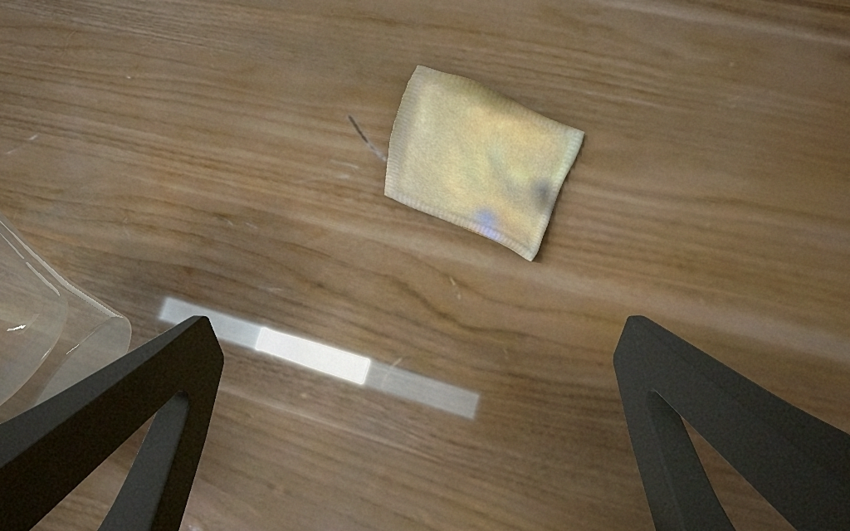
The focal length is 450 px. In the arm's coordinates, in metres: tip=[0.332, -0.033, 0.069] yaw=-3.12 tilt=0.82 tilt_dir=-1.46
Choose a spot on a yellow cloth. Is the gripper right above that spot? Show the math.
Yellow cloth: pixel (504, 197)
Going straight down, the gripper lands at: (450, 339)
Offset right in the image: about 0.031 m
Offset up in the image: about 0.075 m
Image right, in the arm's axes = (cos(yaw), sin(yaw)) = (cos(-3.12), sin(-3.12)) = (-1.000, -0.022)
Image up, in the arm's axes = (-sin(yaw), cos(yaw)) = (0.022, -1.000)
Move = offset right * image right + offset up * image up = 0.031 * (-1.000, -0.022) + 0.075 * (0.022, -1.000) = (-0.029, -0.076) m
Target = tip + move = (0.332, -0.033) + (-0.029, -0.076) = (0.303, -0.109) m
Length of the move = sqrt((-0.029)^2 + (-0.076)^2) = 0.081 m
Lined up (within 0.02 m)? 0.081 >= 0.02, so no
